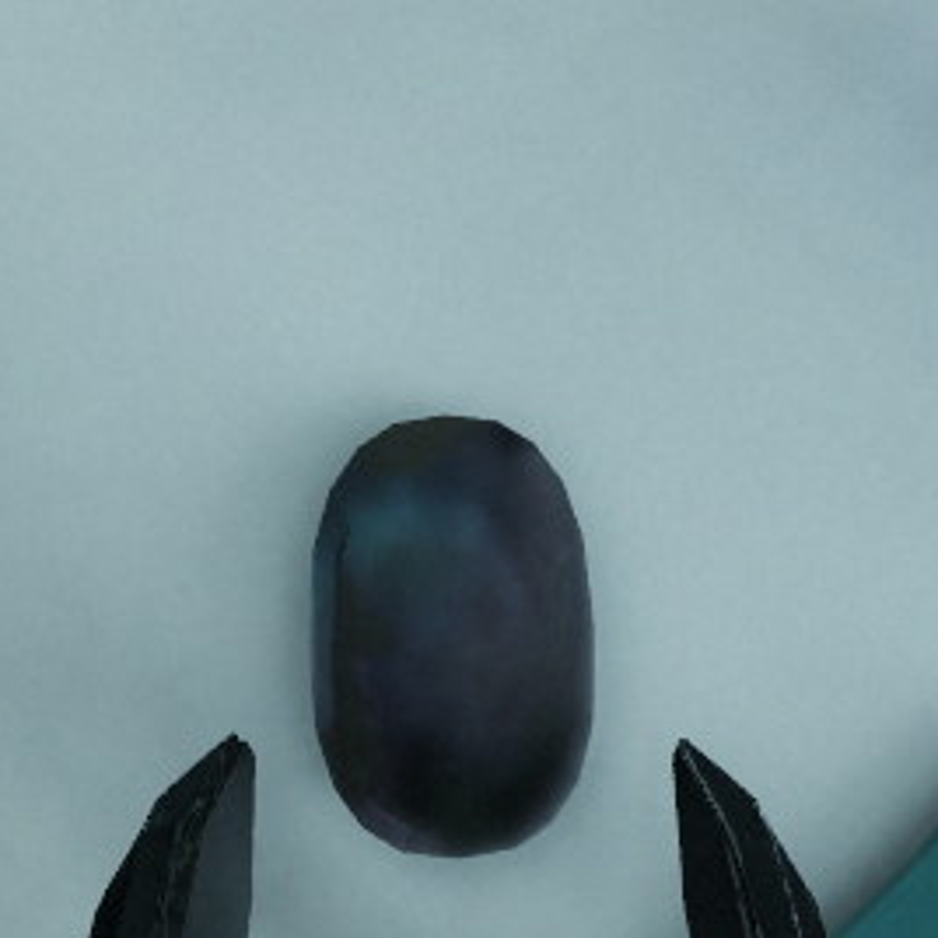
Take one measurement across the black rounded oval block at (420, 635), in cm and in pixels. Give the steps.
True span ≈ 6.1 cm
Edges: (308, 635), (594, 635)
Span in the image = 594 − 308 = 286 px
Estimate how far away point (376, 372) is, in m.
0.179
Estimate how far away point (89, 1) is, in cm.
23.4
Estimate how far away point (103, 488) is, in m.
0.169
